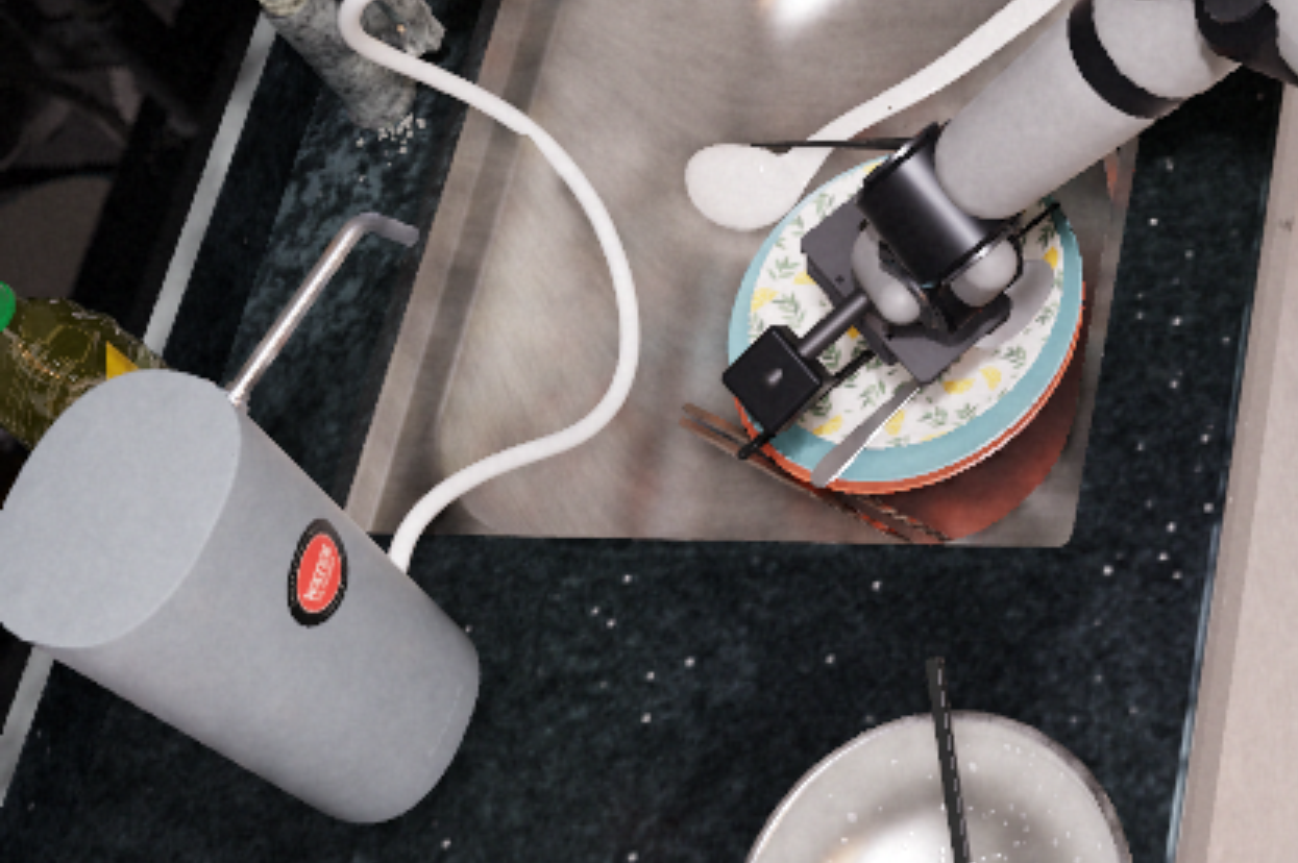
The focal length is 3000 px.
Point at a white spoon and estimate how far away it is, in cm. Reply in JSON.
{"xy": [764, 182], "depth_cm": 190.1}
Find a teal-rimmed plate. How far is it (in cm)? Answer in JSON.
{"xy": [983, 429], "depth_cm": 172.8}
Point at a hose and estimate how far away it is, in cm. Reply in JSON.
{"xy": [495, 464], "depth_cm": 160.6}
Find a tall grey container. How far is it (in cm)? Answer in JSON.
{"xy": [142, 514], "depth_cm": 129.2}
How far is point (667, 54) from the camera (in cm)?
187.9
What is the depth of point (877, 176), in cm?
139.2
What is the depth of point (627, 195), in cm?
182.3
